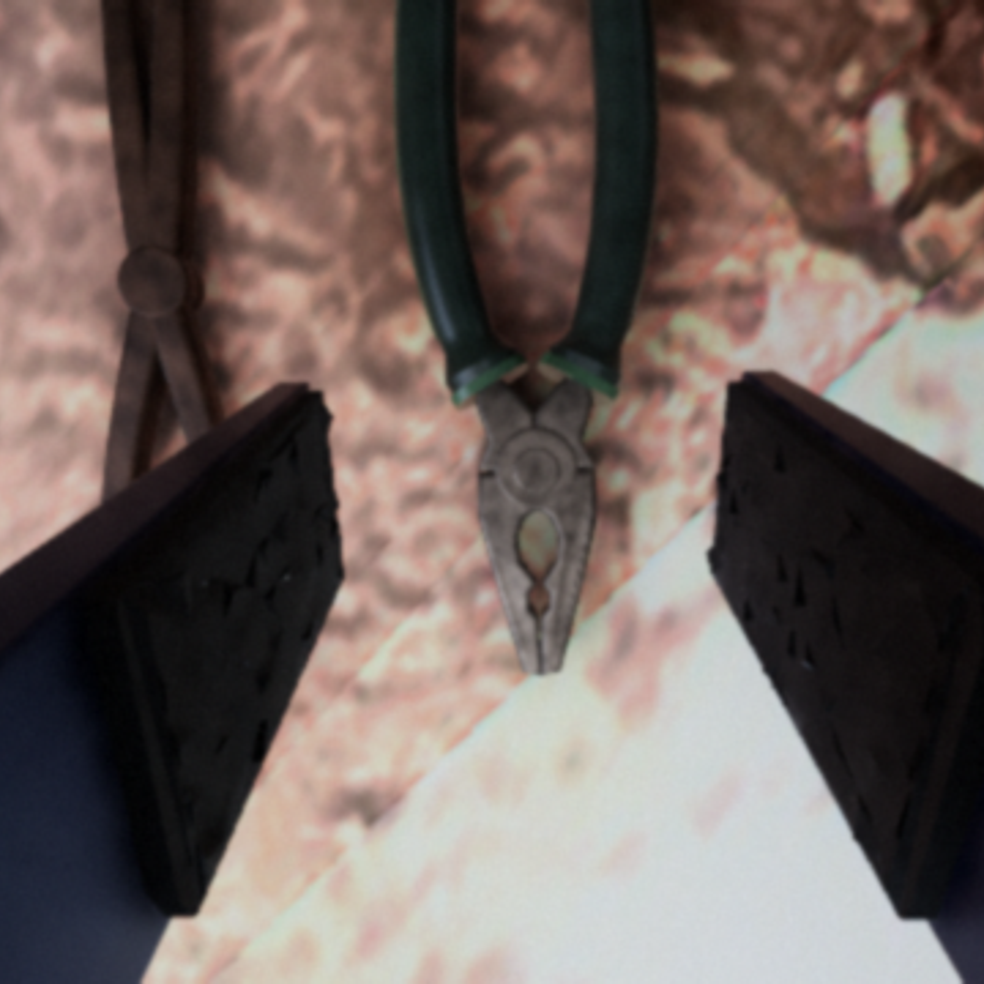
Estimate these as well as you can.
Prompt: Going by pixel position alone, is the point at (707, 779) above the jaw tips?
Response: No.

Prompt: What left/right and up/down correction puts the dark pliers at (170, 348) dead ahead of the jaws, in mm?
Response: Adjust 76 mm left and 3 mm up.

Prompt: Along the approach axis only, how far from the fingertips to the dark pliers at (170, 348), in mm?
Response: About 75 mm, forward only.

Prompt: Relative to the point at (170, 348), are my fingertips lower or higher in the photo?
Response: The fingertips are lower in the photo.

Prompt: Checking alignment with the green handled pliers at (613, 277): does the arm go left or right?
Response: Right!

